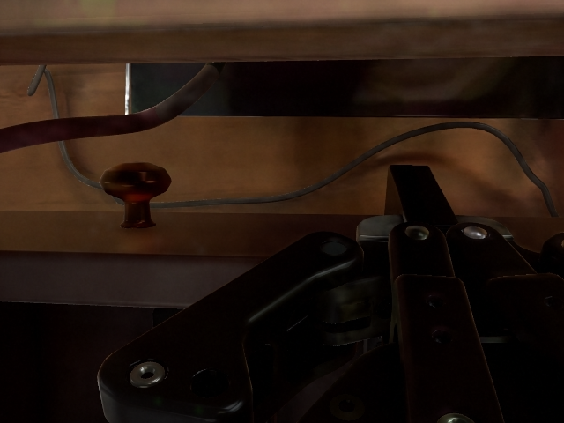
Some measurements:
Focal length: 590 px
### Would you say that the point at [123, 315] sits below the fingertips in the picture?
yes

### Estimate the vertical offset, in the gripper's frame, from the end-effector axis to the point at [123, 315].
down 9.5 centimeters

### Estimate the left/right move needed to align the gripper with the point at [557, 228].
right 6.4 centimeters

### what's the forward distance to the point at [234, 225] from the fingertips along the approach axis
4.7 centimeters

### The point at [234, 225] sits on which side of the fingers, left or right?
left

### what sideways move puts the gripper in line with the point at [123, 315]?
left 10.9 centimeters

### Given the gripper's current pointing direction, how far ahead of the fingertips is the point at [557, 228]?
3.3 centimeters

